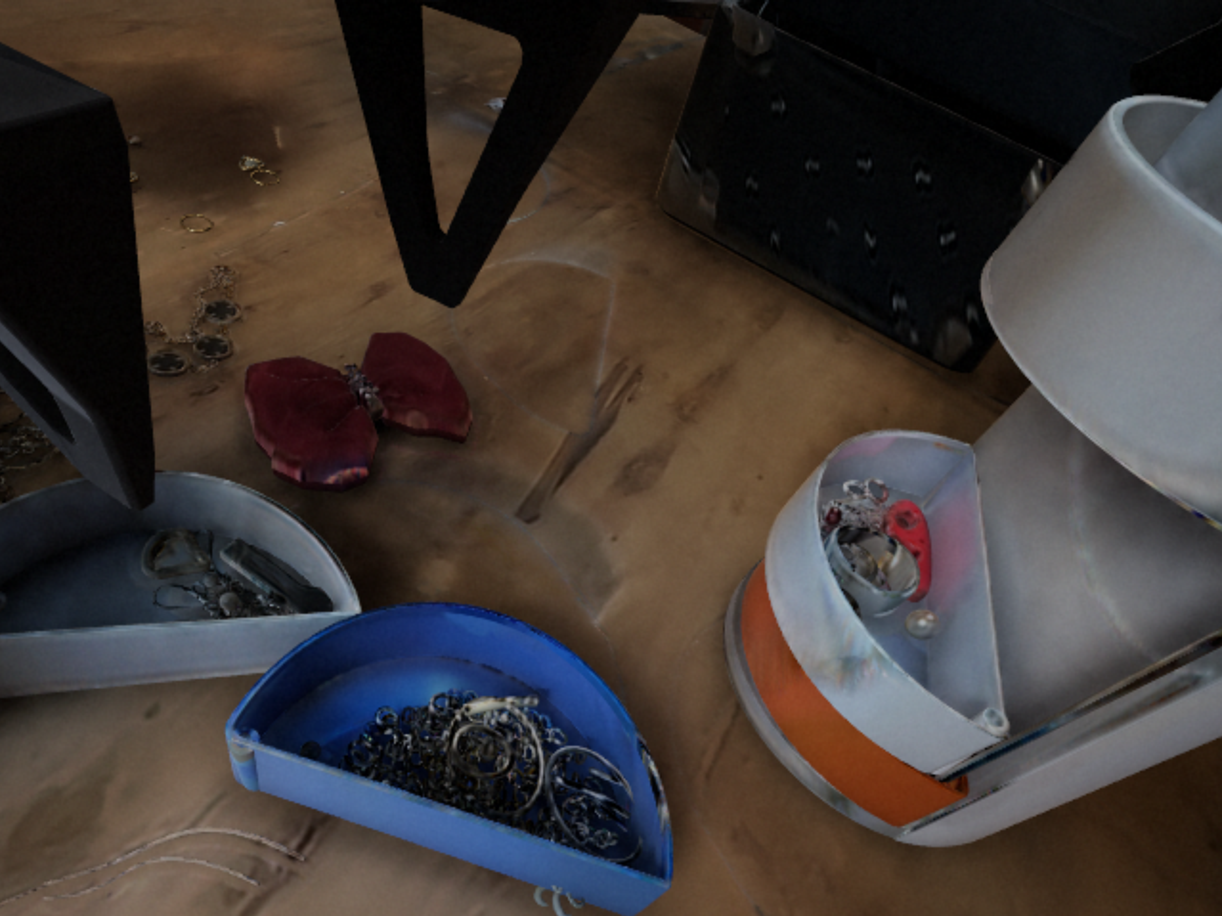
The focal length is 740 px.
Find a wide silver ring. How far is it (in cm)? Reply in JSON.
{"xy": [878, 599], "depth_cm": 19.0}
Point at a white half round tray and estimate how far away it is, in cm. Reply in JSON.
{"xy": [945, 721], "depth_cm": 16.0}
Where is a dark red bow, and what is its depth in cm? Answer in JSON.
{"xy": [291, 408], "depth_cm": 22.8}
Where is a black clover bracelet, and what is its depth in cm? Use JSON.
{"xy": [209, 348], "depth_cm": 24.9}
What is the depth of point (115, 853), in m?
0.157
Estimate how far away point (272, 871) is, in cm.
16.1
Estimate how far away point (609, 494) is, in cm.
25.3
